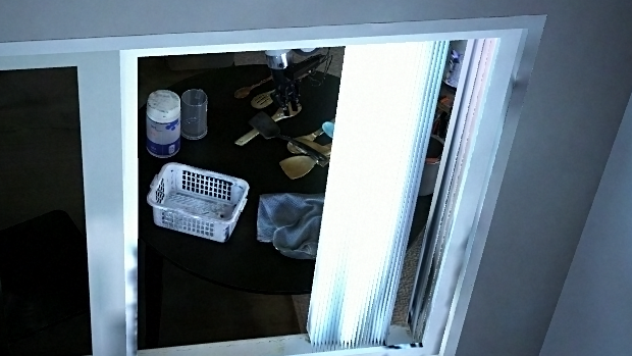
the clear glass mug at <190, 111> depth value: 13.9 ft
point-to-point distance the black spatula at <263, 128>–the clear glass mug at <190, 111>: 0.9 ft
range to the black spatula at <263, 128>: 14.3 ft
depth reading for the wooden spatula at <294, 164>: 14.0 ft
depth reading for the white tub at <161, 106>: 13.5 ft
